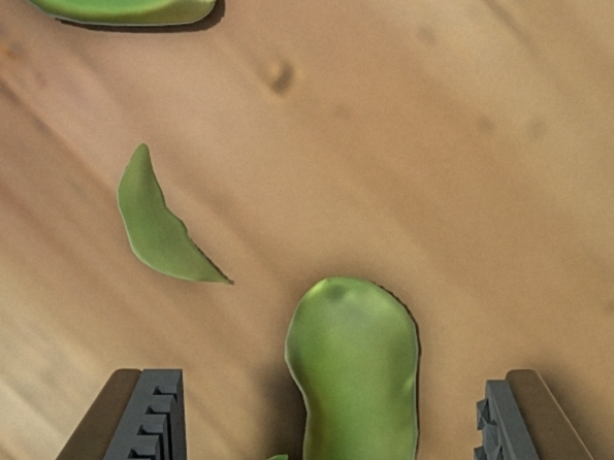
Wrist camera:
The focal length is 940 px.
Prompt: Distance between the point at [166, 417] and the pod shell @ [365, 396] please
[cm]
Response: Roughly 4.8 centimeters in a straight line.

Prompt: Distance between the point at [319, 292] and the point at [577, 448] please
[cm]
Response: Roughly 5.5 centimeters in a straight line.

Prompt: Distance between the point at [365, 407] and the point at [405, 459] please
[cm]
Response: Roughly 1.2 centimeters in a straight line.

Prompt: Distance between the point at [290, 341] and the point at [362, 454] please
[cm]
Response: Roughly 2.0 centimeters in a straight line.

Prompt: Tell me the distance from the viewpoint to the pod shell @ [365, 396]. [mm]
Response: It's about 132 millimeters away.

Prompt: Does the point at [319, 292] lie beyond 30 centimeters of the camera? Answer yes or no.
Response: no

